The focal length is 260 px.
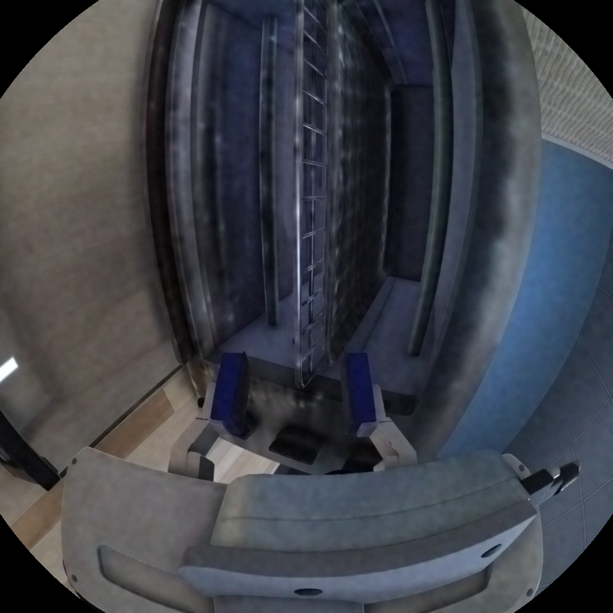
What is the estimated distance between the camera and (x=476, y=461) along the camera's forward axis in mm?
53

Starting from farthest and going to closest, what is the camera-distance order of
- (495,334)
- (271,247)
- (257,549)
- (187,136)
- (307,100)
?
1. (307,100)
2. (271,247)
3. (187,136)
4. (495,334)
5. (257,549)

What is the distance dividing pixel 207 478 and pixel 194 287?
0.396 feet

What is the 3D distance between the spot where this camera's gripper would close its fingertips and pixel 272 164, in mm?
145

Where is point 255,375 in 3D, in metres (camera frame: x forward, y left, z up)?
(0.173, 0.036, -0.049)

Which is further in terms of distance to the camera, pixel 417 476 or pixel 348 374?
pixel 348 374

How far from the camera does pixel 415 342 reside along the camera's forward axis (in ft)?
0.603

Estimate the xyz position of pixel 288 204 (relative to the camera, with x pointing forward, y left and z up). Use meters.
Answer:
(0.254, 0.019, 0.108)

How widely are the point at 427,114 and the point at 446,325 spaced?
1.001ft

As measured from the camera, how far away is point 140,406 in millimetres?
173

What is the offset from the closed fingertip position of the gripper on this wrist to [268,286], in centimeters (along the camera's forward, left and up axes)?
(8.8, 2.6, 4.5)

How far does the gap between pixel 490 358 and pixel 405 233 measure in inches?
10.30

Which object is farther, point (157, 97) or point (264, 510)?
point (157, 97)

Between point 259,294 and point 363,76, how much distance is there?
215 millimetres

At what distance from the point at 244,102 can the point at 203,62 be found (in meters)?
0.052

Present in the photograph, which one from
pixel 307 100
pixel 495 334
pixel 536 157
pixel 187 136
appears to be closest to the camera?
pixel 536 157

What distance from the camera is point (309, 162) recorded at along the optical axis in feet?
0.333

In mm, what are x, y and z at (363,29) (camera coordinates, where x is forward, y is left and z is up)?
(106, -43, 209)

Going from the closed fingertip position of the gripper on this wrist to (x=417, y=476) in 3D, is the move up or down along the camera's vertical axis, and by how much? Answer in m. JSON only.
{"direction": "down", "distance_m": 0.017}

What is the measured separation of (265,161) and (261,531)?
0.205 m

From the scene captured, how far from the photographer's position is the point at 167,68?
0.093m

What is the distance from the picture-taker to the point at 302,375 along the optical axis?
0.174m

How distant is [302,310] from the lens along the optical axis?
263mm

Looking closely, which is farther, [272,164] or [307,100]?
[307,100]

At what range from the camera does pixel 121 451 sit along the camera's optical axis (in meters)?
0.153

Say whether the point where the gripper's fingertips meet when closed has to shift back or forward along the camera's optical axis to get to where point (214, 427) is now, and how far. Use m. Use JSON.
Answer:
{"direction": "back", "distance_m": 0.031}

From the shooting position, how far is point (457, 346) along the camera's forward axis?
0.355ft
